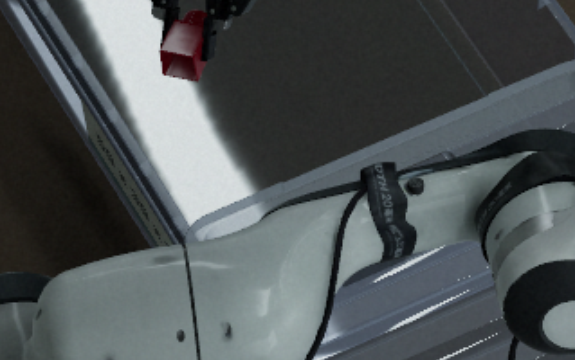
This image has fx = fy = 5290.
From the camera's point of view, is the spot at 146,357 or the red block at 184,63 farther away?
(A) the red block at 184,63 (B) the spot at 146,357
A
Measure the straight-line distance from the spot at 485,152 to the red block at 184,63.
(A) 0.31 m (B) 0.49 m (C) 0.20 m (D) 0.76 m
D
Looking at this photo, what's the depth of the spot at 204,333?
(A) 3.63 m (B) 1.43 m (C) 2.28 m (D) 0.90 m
A
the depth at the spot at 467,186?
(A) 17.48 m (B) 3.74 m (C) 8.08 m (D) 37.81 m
B
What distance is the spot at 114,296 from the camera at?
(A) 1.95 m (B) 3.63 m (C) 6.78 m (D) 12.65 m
B
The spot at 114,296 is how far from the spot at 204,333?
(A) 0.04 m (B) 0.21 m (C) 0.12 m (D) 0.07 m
D
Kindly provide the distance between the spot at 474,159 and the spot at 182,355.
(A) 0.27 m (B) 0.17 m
A
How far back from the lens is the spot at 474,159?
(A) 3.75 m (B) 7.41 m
A
